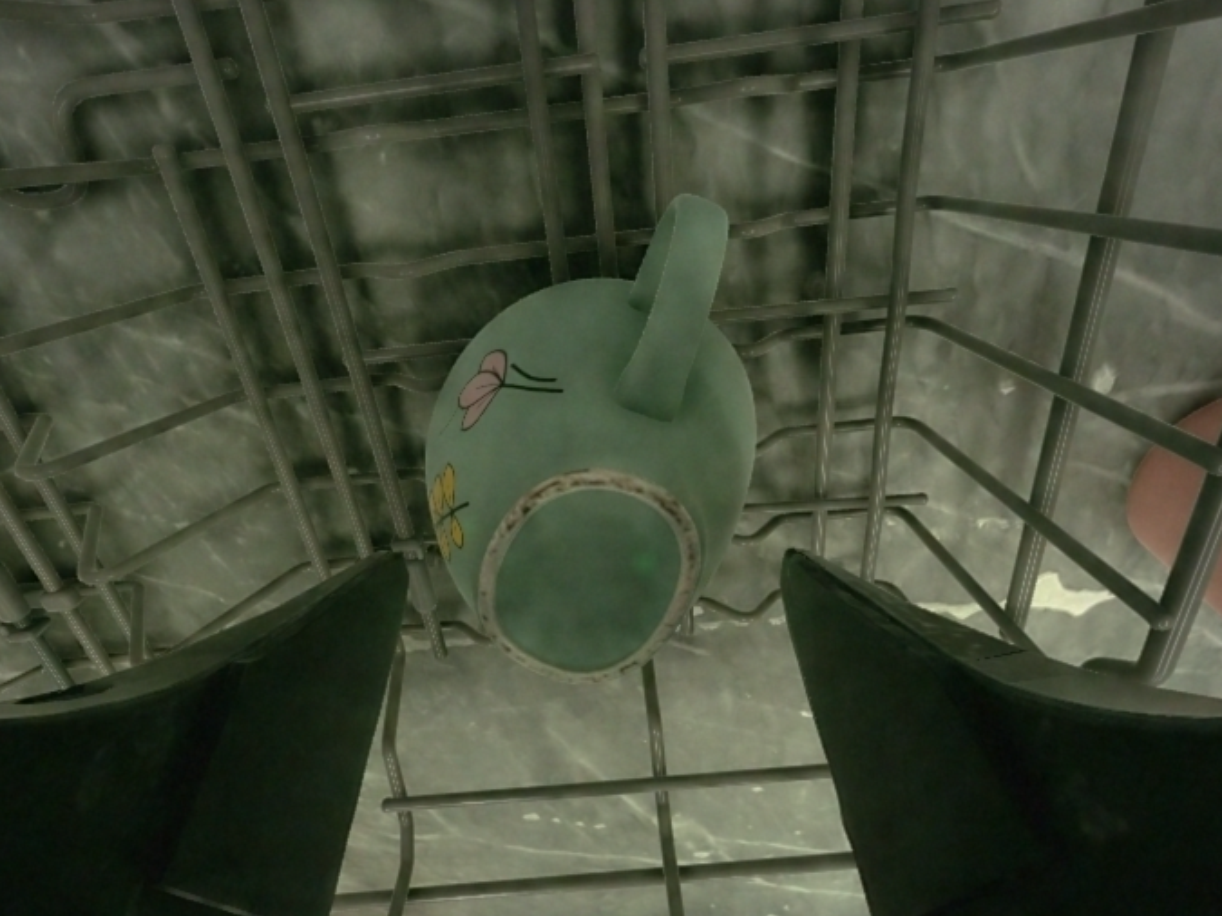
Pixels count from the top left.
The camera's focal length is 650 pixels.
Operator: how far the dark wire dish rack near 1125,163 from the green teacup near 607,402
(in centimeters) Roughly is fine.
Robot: About 9 centimeters, straight-line.
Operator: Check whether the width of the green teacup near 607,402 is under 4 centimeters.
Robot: no
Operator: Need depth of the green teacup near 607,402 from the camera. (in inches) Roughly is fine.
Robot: It's roughly 5 inches from the lens.
